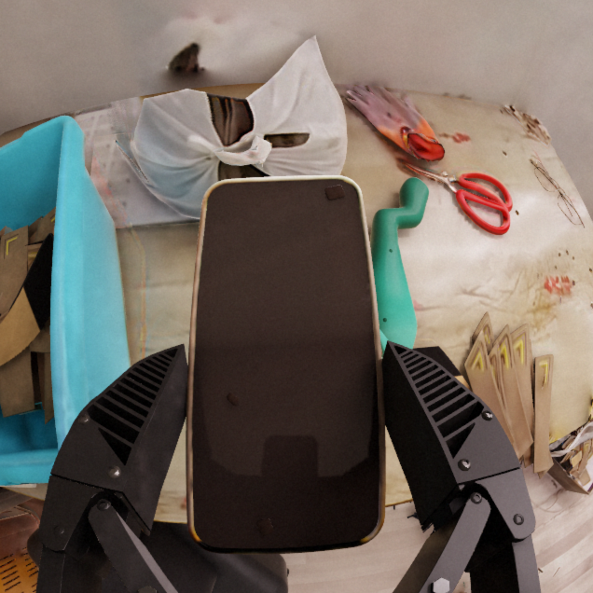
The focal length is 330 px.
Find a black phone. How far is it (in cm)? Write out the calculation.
Location: (277, 400)
Opposite edges: (187, 365), (382, 365)
Span in the image = 382 - 187 = 195 px
Actual span ~ 7.5 cm
Distance = focal length * actual span / span in the image = 330 * 7.5 / 195 = 12.7 cm
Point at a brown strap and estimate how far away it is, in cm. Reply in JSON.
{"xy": [517, 410], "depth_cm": 29.7}
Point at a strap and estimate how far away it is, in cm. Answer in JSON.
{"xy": [32, 296], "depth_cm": 24.8}
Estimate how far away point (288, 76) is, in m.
0.324
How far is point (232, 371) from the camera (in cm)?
12.1
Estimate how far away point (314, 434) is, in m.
0.111
